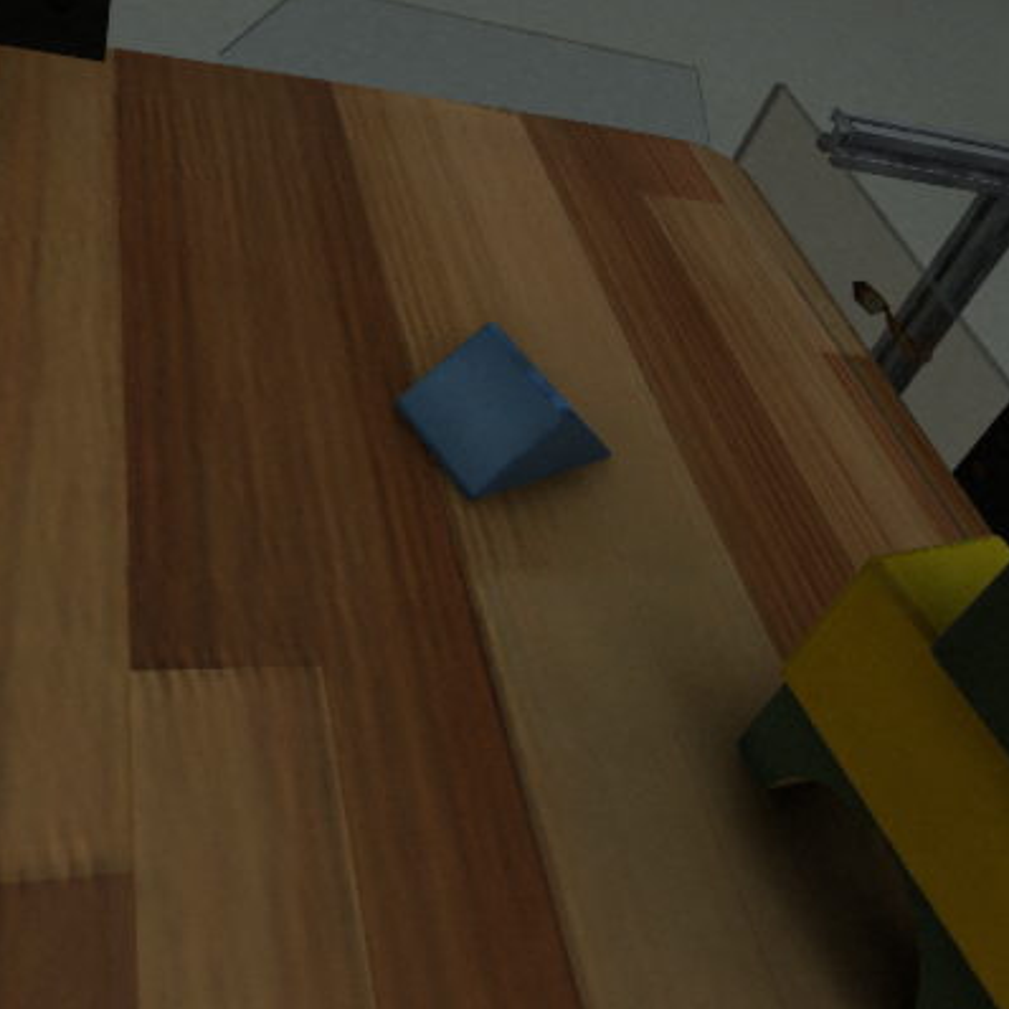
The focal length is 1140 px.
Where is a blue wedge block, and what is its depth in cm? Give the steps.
Pixel: (467, 404)
Opposite edges: (442, 360), (542, 478)
Span in the image = √((542 - 442)² + (478 - 360)²) = 155 px
True span ≈ 3.2 cm
Distance from the camera = focal length · true span / span in the image = 1140 · 3.2 / 155 = 23.5 cm
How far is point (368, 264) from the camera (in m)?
0.270
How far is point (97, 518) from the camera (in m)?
0.192
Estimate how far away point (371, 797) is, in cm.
17.1
